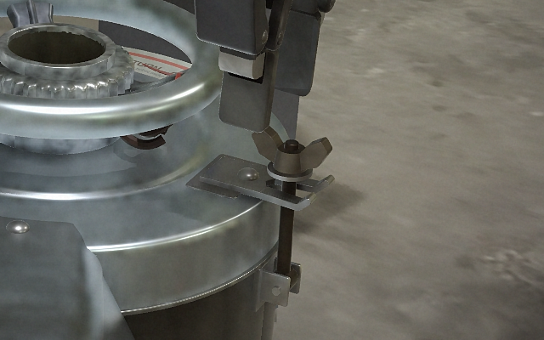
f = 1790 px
What's the distance between pixel [333, 60] and pixel [73, 141] in metres?
1.26
For pixel [389, 288] and pixel [203, 335], how much farther from the camera is the first in metres?
0.80
Camera-to-pixel [73, 141] range in metres?
0.79
how far pixel [203, 335] from pixel [389, 288]
Answer in metres.
0.81
